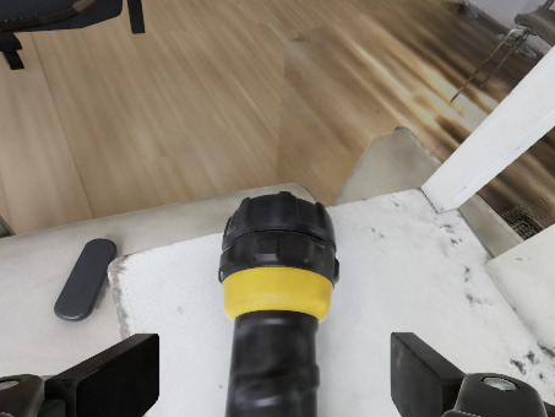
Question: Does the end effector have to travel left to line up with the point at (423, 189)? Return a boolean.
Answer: false

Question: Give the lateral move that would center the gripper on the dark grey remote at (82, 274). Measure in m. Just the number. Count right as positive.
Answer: -0.262

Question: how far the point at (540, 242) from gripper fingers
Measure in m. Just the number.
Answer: 0.225

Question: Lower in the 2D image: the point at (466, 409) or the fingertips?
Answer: the point at (466, 409)

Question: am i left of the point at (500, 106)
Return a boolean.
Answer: true

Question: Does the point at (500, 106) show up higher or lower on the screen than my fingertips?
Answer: higher

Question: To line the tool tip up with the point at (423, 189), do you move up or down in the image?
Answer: up

